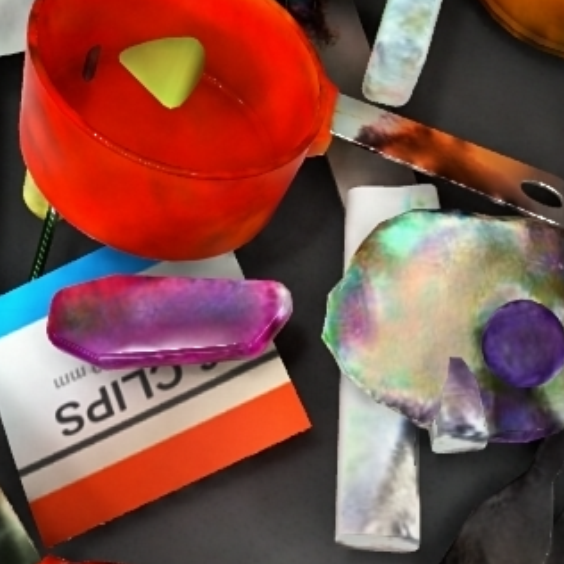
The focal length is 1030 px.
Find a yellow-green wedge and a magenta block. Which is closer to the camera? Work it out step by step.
Yellow-green wedge: at (186, 58), depth ≈ 28.1 cm
Magenta block: at (102, 340), depth ≈ 24.4 cm
Compare the depths: 24.4 < 28.1
Answer: magenta block
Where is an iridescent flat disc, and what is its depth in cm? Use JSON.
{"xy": [436, 293], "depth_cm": 24.3}
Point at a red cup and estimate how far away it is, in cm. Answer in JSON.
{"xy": [254, 131], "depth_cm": 28.4}
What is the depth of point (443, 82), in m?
0.29
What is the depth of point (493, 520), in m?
0.25
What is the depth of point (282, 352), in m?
0.27
